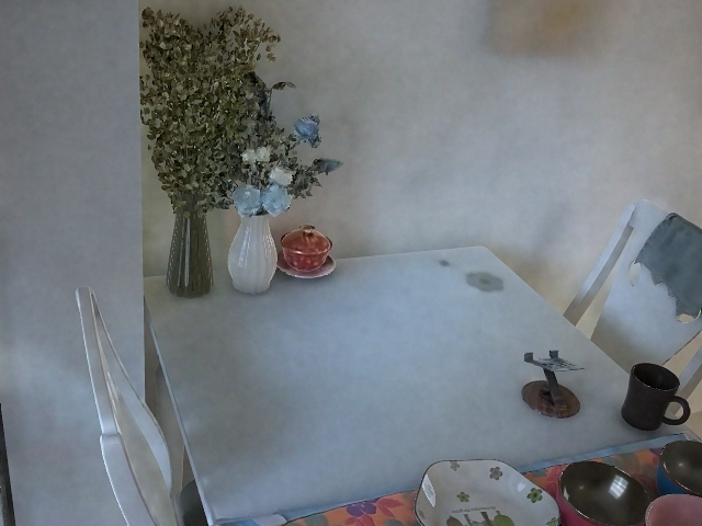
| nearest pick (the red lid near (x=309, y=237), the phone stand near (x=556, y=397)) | the phone stand |
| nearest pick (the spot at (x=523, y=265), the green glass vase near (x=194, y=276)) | the green glass vase near (x=194, y=276) |
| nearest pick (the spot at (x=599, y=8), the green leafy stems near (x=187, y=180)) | the green leafy stems near (x=187, y=180) |
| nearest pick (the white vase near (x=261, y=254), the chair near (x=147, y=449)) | the chair |
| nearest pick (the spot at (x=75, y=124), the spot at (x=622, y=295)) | the spot at (x=75, y=124) |
